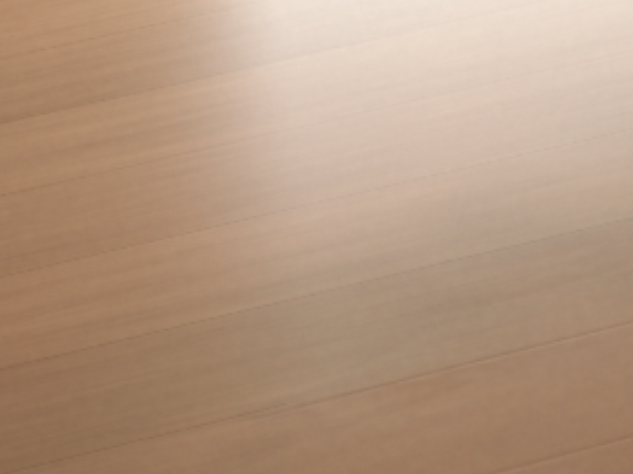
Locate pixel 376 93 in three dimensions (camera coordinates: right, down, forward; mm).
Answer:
(70, -169, 2549)

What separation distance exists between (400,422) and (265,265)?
326mm

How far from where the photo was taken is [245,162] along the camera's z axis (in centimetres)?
245.8

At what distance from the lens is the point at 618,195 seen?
2283mm

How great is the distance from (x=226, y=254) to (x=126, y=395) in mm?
250

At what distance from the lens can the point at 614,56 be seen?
2.542 metres

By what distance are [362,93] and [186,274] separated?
15.60 inches

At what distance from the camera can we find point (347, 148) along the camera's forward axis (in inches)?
96.43

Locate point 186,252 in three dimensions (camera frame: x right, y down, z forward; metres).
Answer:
(-0.139, 0.017, 2.313)

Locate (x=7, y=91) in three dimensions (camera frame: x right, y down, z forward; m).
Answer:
(-0.381, -0.179, 2.693)

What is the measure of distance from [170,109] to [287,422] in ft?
2.181

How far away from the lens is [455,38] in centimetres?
263.8

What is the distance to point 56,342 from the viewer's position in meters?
2.204

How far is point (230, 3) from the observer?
281.3 cm

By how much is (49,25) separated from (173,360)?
32.33 inches

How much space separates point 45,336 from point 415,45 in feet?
2.196

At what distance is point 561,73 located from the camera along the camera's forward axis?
8.281ft

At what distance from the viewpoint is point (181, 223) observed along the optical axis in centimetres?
236.5
